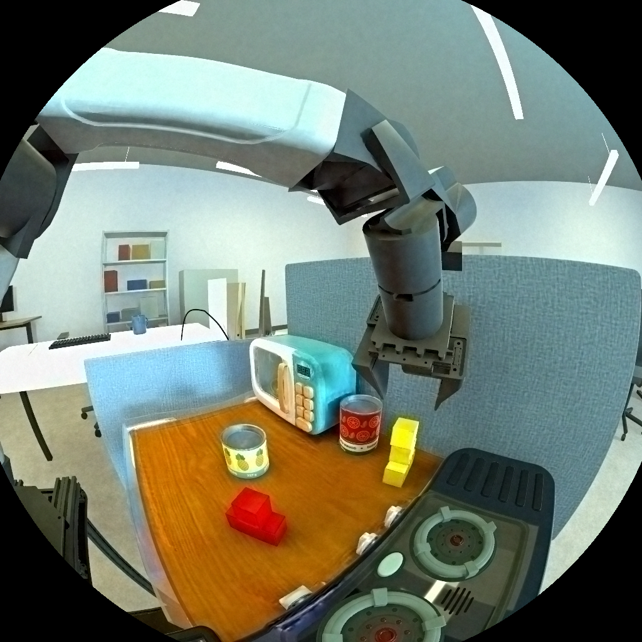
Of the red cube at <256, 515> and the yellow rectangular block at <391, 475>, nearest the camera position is the red cube.
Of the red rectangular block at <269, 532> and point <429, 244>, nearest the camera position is point <429, 244>.
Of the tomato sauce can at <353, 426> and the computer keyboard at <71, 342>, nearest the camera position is the tomato sauce can.
